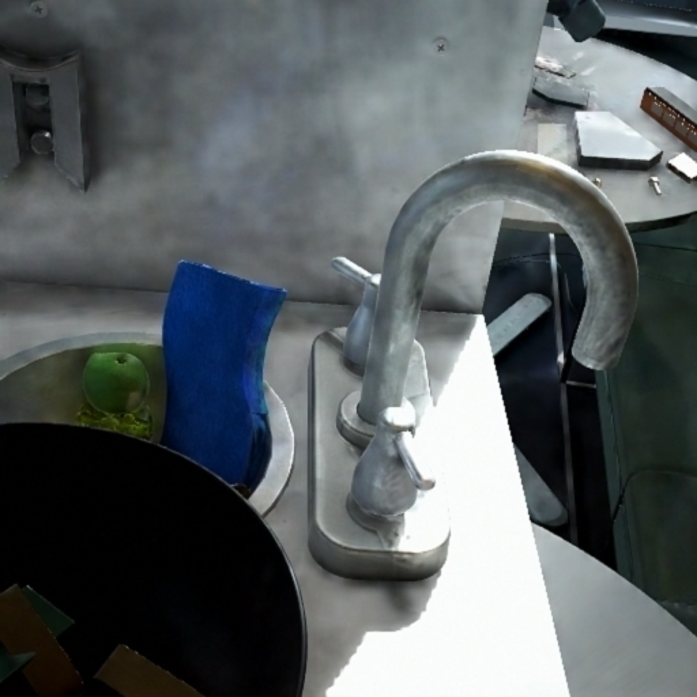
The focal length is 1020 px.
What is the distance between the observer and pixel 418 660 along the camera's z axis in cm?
38.9

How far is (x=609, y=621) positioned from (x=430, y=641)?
648 millimetres

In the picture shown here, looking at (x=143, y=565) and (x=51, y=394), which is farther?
(x=51, y=394)

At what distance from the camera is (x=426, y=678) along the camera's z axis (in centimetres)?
38.3

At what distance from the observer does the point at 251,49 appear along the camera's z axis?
48.7 cm

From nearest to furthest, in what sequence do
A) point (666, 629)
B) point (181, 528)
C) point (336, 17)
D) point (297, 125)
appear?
point (181, 528), point (336, 17), point (297, 125), point (666, 629)

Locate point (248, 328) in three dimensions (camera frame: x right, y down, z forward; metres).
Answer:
(-0.047, -0.009, 0.476)

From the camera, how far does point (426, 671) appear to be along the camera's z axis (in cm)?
38.5

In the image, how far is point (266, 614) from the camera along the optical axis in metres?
0.312

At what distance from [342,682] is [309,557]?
0.201ft

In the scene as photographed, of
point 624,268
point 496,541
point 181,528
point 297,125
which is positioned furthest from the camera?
point 297,125

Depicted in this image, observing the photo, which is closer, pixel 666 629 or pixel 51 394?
pixel 51 394

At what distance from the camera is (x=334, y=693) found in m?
0.373

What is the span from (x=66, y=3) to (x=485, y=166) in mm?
226

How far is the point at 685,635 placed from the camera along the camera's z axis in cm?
98.3

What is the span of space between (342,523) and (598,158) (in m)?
1.498

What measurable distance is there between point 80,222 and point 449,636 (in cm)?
29.3

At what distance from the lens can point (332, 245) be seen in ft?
1.818

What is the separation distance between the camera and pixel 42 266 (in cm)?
55.7

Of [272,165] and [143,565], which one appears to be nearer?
[143,565]

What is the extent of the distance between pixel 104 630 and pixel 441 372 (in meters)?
0.246

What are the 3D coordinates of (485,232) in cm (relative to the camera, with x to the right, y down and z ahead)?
(7.4, -6.3, 55.1)

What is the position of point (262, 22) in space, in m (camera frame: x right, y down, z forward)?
(-0.041, -0.154, 0.480)
